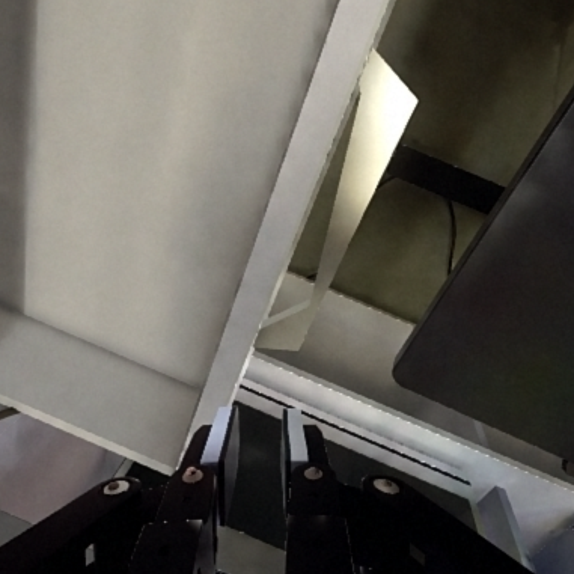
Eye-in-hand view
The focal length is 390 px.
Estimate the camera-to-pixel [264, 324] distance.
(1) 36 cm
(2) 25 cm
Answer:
(2)
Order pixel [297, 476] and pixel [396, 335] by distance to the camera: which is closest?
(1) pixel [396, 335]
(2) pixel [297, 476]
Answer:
(2)
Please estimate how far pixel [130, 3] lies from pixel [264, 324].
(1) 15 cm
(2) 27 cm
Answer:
(2)
